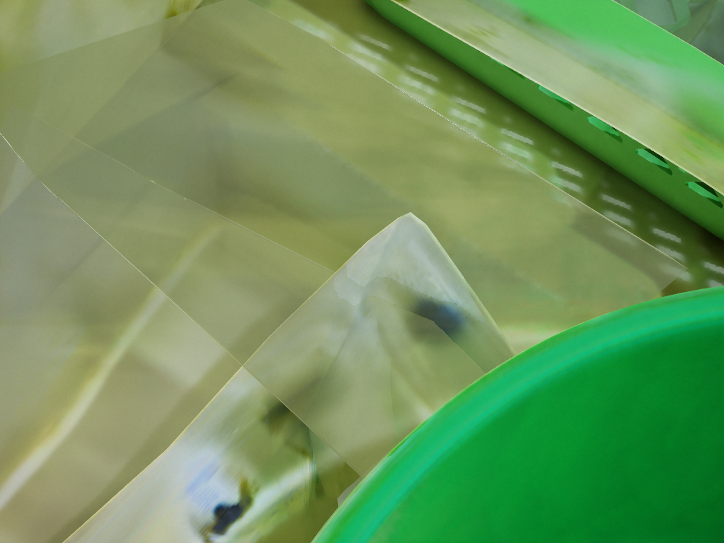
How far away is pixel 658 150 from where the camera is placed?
587 mm

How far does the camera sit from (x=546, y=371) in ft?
1.61

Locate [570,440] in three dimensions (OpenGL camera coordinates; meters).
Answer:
(0.061, -0.049, -0.545)

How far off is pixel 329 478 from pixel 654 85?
15.9 cm

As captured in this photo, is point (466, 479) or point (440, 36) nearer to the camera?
point (466, 479)

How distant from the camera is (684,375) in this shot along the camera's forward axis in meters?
0.53

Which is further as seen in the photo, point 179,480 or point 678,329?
point 179,480

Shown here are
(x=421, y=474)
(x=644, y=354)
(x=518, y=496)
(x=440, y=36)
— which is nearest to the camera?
(x=421, y=474)

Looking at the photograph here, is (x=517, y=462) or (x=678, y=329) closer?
(x=678, y=329)

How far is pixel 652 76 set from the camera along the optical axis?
22.60 inches

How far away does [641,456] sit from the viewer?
0.57 meters

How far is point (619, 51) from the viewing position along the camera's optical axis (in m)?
0.58

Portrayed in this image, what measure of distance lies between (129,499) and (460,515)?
10.0 cm

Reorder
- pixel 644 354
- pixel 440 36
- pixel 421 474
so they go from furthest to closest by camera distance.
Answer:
pixel 440 36 > pixel 644 354 > pixel 421 474

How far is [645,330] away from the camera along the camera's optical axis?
50.0 centimetres

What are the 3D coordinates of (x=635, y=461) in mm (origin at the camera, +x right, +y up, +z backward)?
(84, -58, -569)

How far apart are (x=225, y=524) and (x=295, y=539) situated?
23 millimetres

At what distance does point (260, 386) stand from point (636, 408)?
0.385 feet

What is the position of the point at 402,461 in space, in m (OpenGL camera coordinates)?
(0.010, -0.049, -0.475)

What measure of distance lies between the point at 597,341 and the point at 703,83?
11.8 centimetres

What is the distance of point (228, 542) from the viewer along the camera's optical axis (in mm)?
574

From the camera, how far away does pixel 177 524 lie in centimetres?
56.9

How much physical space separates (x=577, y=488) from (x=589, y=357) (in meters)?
0.09
